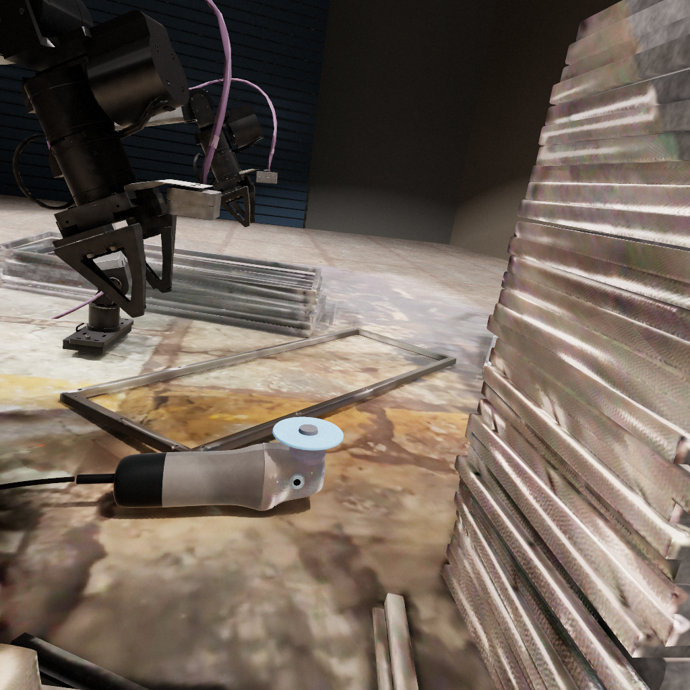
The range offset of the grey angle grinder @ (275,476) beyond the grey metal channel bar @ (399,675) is 7.9 inches.
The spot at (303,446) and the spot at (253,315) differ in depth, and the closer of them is the spot at (303,446).
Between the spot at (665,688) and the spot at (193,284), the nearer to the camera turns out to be the spot at (665,688).
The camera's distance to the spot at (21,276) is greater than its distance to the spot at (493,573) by 41.7 inches.
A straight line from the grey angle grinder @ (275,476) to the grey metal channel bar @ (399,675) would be 10.7 inches long.
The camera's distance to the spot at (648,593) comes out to 13.2 inches.
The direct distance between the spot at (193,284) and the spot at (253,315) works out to 7.3 inches.
